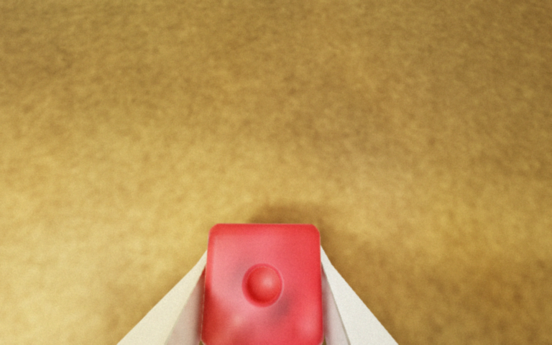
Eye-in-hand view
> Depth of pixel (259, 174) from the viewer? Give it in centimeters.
12.4 cm
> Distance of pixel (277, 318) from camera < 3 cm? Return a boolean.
False
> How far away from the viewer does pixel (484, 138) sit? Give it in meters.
0.133 m
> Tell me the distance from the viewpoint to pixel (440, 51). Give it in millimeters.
150 mm
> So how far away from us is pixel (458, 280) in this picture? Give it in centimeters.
11.1 cm
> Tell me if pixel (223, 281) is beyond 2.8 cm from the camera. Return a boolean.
True
